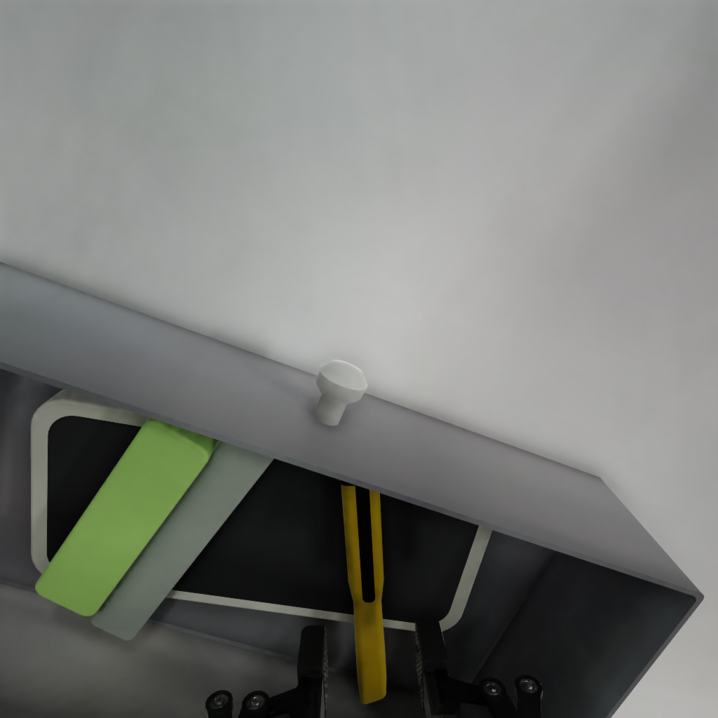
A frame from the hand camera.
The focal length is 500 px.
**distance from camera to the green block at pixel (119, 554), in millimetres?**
163 mm or so.

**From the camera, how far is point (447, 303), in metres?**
Estimated at 0.169 m.

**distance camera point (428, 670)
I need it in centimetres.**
It's roughly 14.9 cm from the lens.

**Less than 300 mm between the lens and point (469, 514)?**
yep

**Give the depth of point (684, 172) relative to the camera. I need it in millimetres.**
156 mm, roughly.

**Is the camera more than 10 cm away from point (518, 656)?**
yep

